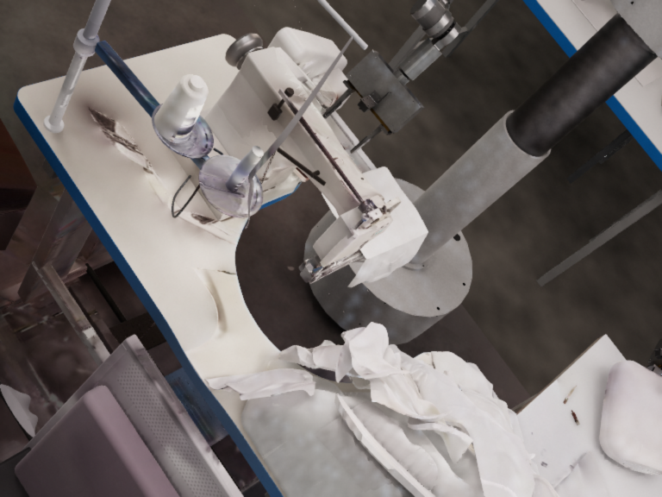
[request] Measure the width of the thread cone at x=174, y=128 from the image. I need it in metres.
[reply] 0.06 m.
